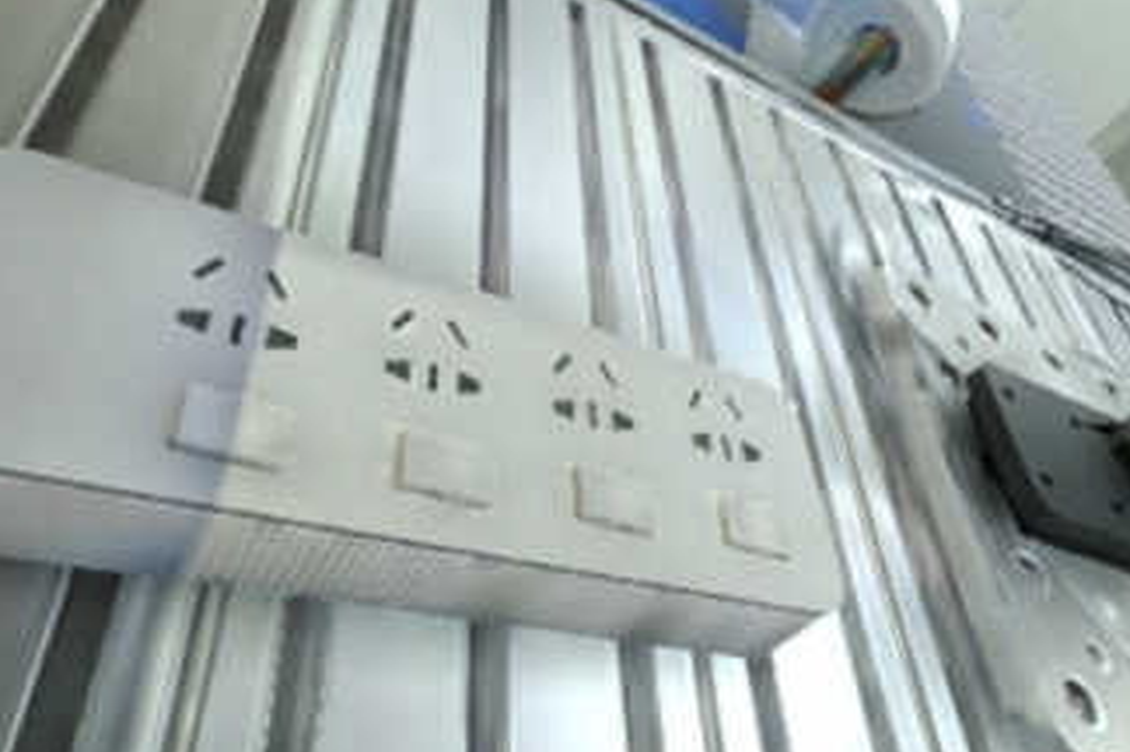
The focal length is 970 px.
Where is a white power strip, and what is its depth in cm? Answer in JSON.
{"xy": [606, 452], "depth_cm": 23.2}
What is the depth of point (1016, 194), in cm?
100.9
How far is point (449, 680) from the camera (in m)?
0.205
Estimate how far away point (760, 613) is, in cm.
23.5
